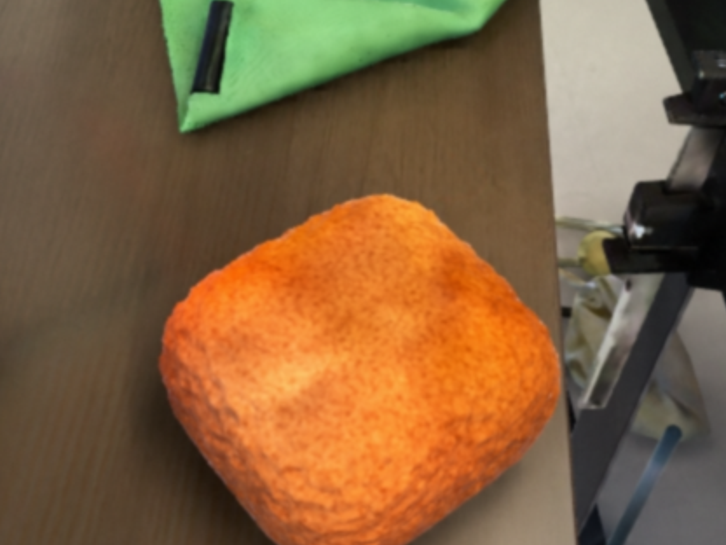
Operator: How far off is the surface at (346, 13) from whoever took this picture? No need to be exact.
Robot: 20 in
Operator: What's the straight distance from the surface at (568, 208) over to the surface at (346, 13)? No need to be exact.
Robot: 37 in
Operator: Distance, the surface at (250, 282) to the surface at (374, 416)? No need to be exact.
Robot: 2 in
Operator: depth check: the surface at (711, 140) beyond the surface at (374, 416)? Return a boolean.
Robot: true
